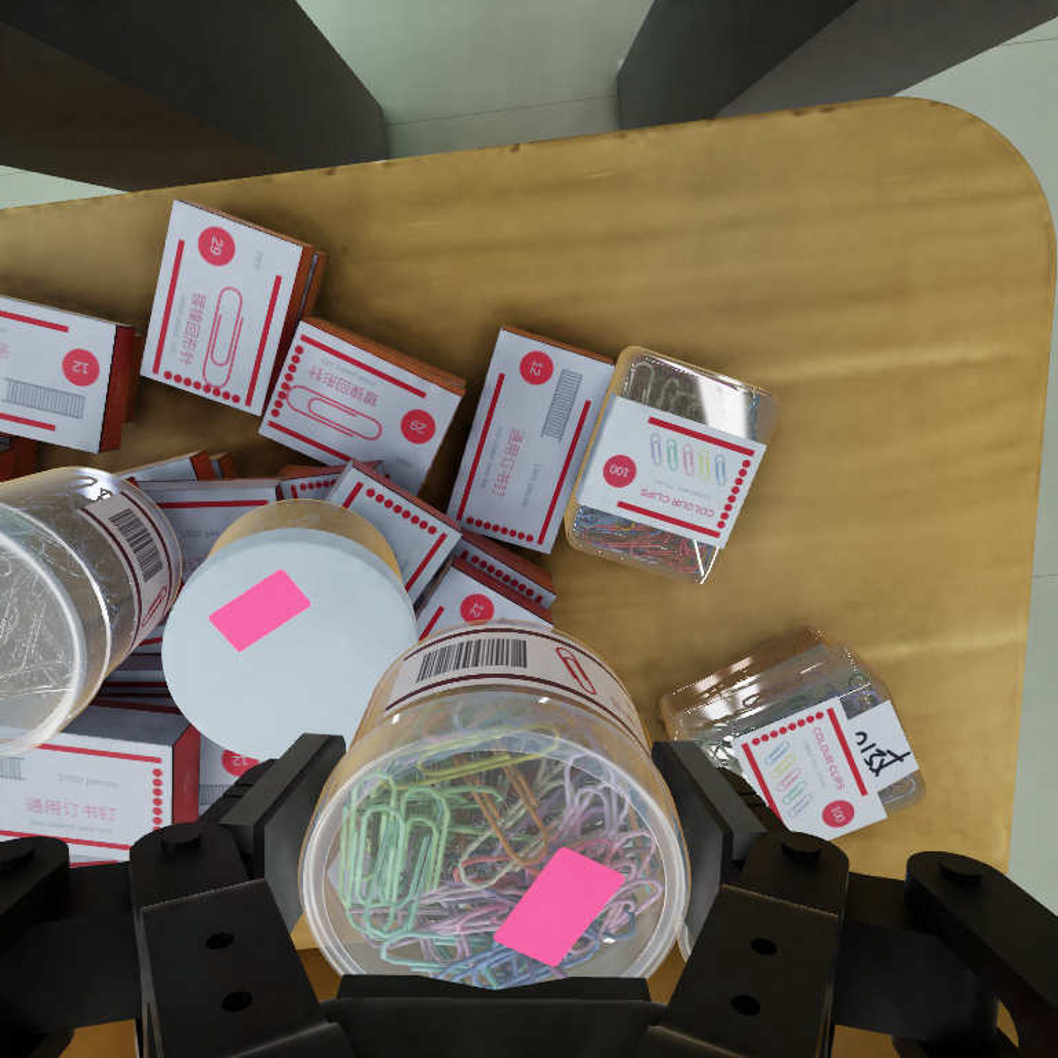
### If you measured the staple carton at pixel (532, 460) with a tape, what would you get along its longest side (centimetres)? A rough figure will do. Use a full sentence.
The overall length of the staple carton at pixel (532, 460) works out to 7 cm.

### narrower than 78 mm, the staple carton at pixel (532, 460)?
Yes.

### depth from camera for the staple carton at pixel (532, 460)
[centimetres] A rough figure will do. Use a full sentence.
The camera sees the staple carton at pixel (532, 460) at a depth of 26 cm.

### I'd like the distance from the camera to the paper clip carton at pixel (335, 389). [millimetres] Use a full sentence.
Looking through the camera, the paper clip carton at pixel (335, 389) is about 242 mm away.

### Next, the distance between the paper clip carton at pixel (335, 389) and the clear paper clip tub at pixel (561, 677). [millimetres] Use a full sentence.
The distance separating the paper clip carton at pixel (335, 389) and the clear paper clip tub at pixel (561, 677) is roughly 143 mm.

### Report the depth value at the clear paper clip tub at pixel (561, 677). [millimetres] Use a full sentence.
The clear paper clip tub at pixel (561, 677) has a depth from the camera of 132 mm.

